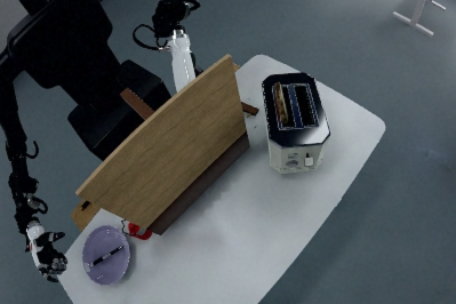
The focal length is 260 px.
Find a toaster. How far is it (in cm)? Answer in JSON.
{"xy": [305, 130], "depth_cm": 60.9}
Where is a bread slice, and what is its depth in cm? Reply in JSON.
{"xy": [278, 93], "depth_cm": 61.0}
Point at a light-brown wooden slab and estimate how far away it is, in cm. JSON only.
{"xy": [78, 216], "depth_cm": 80.2}
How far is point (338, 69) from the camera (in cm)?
182.3
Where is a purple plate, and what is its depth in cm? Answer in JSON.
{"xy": [95, 241], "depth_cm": 74.7}
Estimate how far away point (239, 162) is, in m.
0.80
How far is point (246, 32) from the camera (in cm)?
210.9
